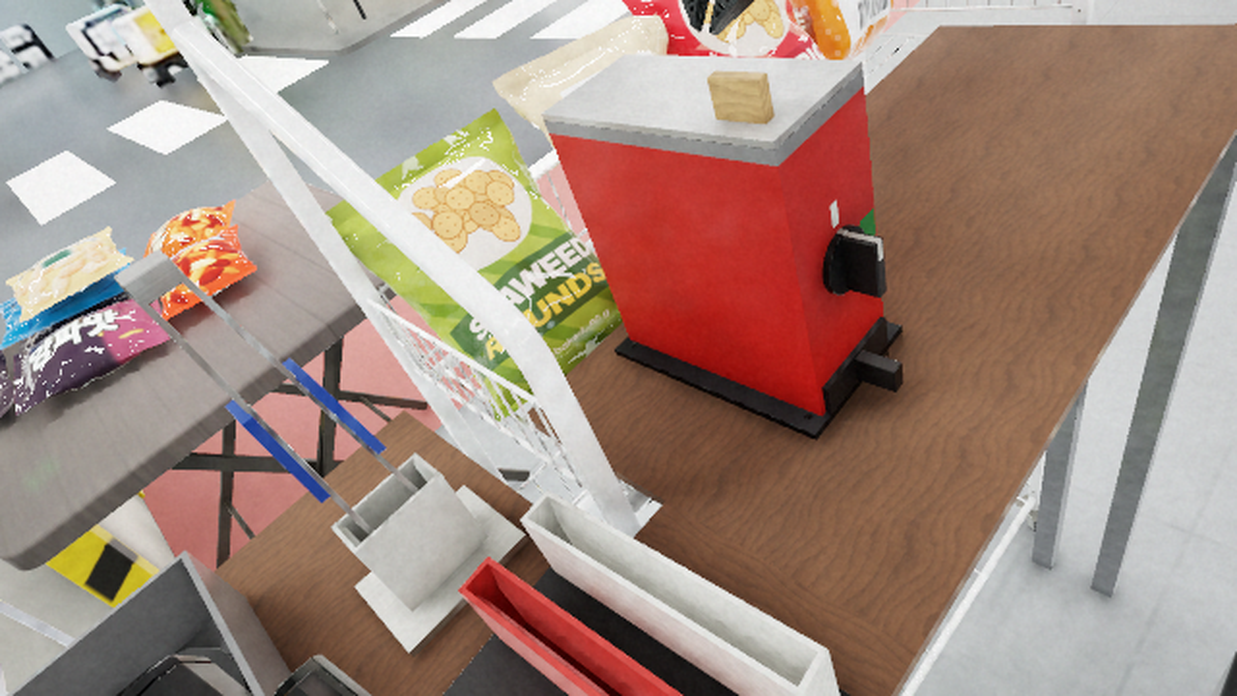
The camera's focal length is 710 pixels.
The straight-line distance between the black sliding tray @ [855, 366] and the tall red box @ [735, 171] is 15.7 cm.
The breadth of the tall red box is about 17.6 cm.
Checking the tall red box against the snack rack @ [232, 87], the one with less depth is the tall red box.
